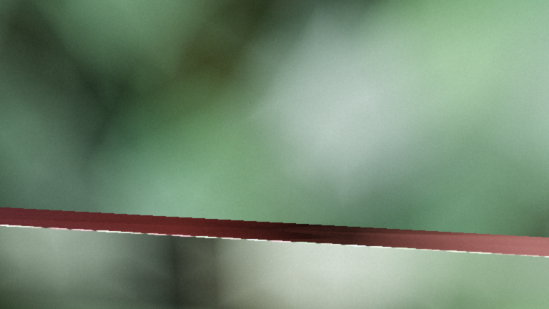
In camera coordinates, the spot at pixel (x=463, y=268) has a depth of 40.7 centimeters.
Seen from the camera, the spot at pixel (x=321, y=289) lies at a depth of 42.4 centimeters.
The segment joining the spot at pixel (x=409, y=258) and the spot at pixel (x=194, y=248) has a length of 13.5 centimeters.
